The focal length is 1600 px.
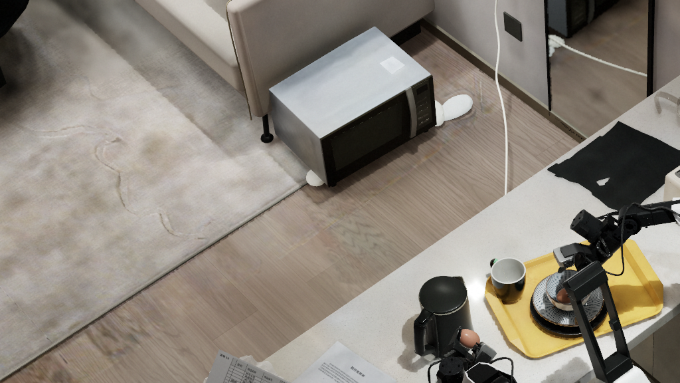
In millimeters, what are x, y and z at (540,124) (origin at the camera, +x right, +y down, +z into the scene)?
(726, -244, 5793)

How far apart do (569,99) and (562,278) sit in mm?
1578

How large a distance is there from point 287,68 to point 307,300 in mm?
870

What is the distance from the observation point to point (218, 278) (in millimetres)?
5492

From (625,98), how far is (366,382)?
170.0cm

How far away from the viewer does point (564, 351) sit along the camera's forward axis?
13.307ft

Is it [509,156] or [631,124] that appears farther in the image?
[509,156]

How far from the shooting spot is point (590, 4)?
5.159m

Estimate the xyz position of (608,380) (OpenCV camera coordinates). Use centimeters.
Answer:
(63.5, 44.6, 377.6)

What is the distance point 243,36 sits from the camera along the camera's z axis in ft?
17.939

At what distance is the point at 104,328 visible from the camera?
5409 millimetres

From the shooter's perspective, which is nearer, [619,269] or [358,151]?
[619,269]

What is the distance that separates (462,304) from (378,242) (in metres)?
1.551

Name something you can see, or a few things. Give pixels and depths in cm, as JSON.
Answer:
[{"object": "black cloth", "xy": [627, 153], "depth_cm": 448.3}, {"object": "mug", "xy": [507, 292], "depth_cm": 412.4}]

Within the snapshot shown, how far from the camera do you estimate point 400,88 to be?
220.67 inches

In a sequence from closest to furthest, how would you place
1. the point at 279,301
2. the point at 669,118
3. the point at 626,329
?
the point at 626,329, the point at 669,118, the point at 279,301

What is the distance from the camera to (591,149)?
4.511 m

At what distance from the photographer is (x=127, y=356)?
17.432 ft
